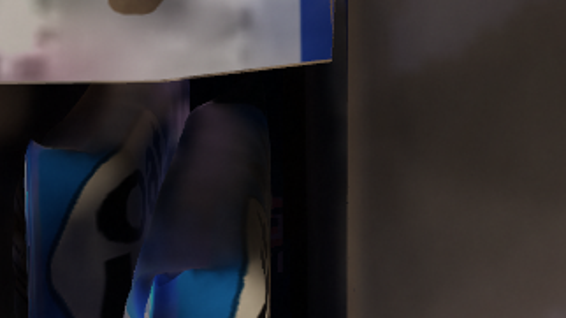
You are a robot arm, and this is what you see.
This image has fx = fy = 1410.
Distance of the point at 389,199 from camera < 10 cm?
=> No.
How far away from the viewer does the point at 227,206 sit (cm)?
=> Approx. 17.9 cm.
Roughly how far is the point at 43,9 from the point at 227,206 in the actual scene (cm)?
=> Approx. 5.4 cm.
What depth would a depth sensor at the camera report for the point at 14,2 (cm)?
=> Approx. 13.2 cm.
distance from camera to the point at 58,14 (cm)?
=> Approx. 13.2 cm.
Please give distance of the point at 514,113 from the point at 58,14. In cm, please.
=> Approx. 4.3 cm.
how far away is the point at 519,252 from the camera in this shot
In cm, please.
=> Approx. 13.3 cm.
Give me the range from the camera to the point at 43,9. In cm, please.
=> Approx. 13.2 cm.
